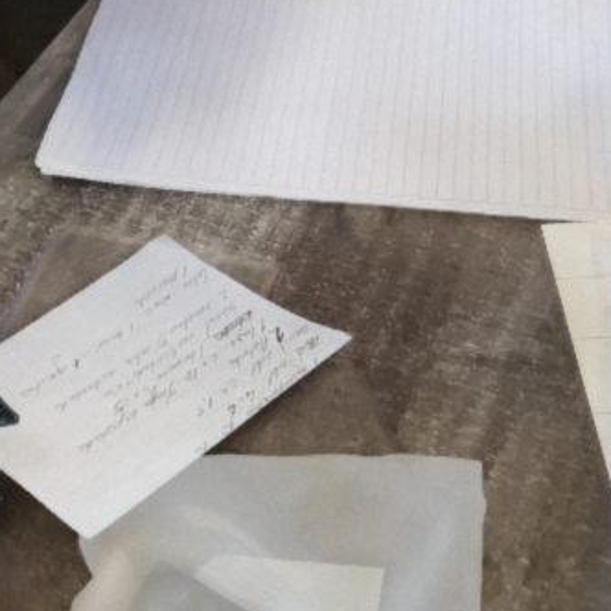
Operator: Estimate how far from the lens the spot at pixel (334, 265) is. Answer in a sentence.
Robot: Its depth is about 17.8 inches.
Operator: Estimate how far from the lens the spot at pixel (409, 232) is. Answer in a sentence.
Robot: Its depth is about 18.3 inches.
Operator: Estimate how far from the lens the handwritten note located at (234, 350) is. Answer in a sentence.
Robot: Its depth is about 16.3 inches.
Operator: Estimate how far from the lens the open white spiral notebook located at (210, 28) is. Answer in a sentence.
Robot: Its depth is about 22.4 inches.
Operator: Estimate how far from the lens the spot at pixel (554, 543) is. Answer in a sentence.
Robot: Its depth is about 14.1 inches.
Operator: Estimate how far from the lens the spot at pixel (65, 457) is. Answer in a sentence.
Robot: Its depth is about 14.2 inches.
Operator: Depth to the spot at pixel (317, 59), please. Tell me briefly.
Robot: About 21.6 inches.
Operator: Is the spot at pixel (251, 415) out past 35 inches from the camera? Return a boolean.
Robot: false
